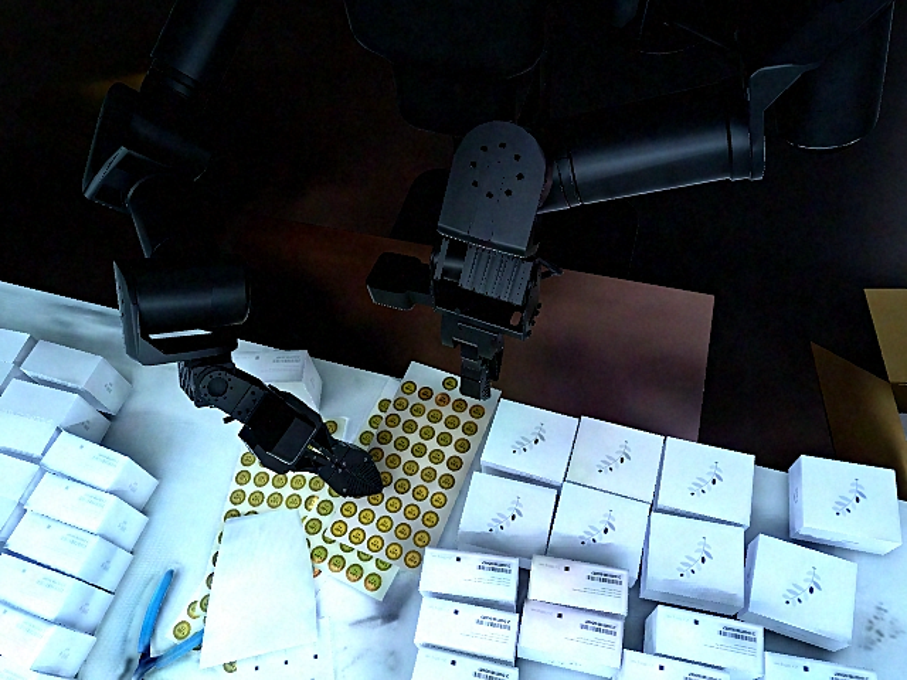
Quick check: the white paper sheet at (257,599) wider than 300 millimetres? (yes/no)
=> no
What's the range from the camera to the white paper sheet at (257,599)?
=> 835 millimetres
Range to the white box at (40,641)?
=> 751 millimetres
